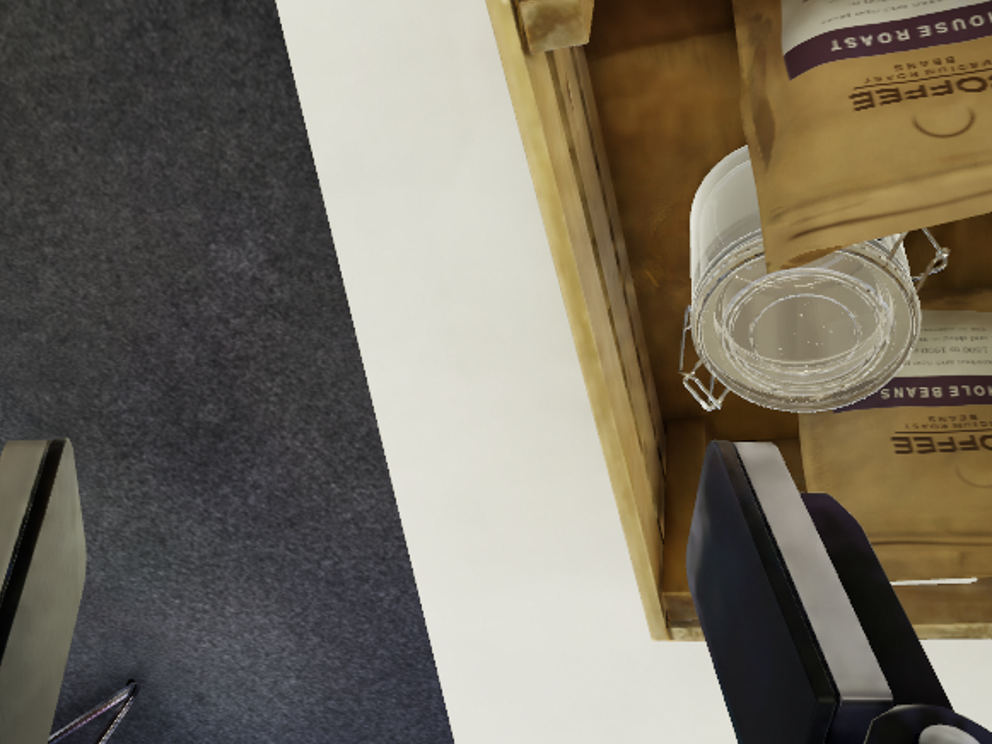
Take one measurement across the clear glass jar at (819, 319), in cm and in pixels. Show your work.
Actual size ~ 9.8 cm
Opposite edges: (691, 261), (907, 359)
Size in the image = sqrt((907 - 691)**2 + (359 - 261)**2) = 237 px
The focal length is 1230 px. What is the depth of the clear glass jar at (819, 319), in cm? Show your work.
Depth = focal length * actual size / size in the image = 1230 * 9.8 / 237 = 50.9 cm
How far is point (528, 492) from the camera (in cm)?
76.3
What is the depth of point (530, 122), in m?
0.464
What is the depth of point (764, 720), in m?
0.118
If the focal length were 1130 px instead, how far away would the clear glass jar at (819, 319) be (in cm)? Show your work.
Depth = focal length * actual size / size in the image = 1130 * 9.8 / 237 = 46.7 cm
